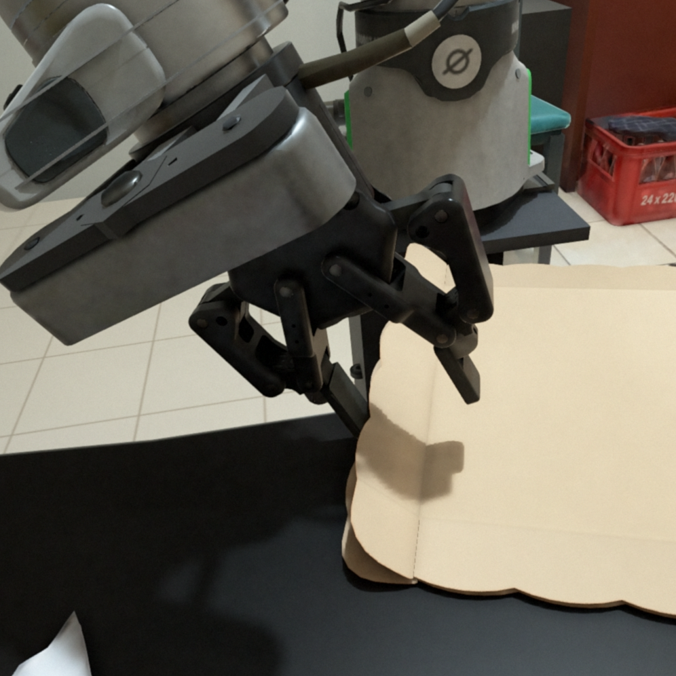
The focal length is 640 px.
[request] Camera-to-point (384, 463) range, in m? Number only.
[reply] 0.312
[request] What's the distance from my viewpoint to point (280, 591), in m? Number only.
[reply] 0.283
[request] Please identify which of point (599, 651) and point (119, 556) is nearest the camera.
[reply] point (599, 651)
